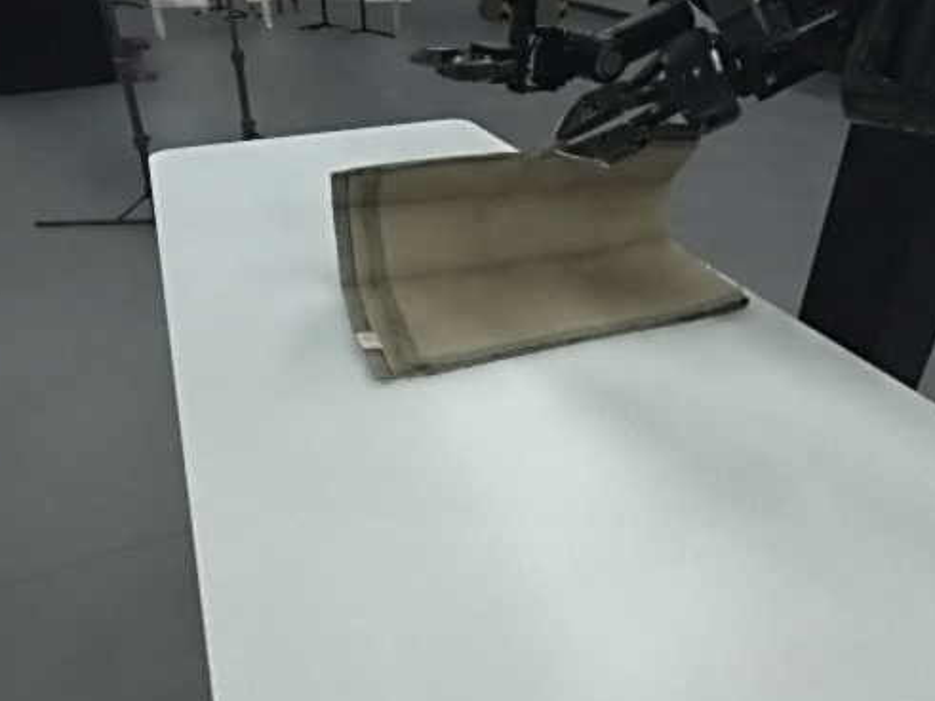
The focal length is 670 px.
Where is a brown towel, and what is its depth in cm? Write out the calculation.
Location: (545, 258)
Opposite edges: (340, 280), (668, 225)
Apparent size = √((668 − 340)² + (280 − 225)²) = 333 px
Real size ≈ 40.3 cm
Depth = focal length × real size ÷ apparent size = 670 × 40.3 ÷ 333 = 81.1 cm
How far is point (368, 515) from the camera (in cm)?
46.5
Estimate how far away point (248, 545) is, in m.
0.44
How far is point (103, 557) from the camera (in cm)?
134.4
